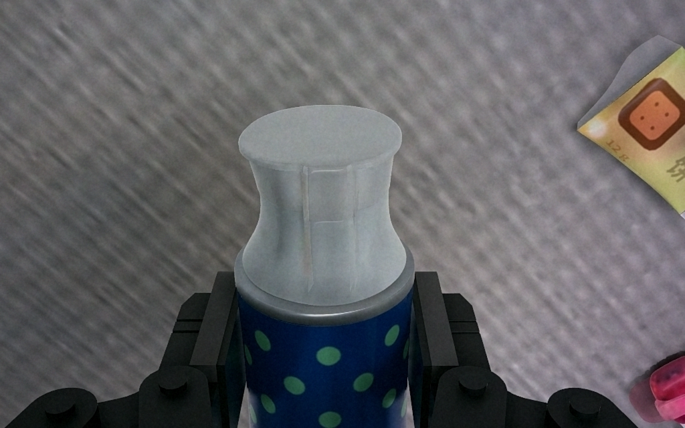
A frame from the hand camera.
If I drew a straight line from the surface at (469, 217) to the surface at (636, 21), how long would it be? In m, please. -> 0.090 meters
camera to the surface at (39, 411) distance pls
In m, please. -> 0.129 meters
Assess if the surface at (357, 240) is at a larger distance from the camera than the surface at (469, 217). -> Nope
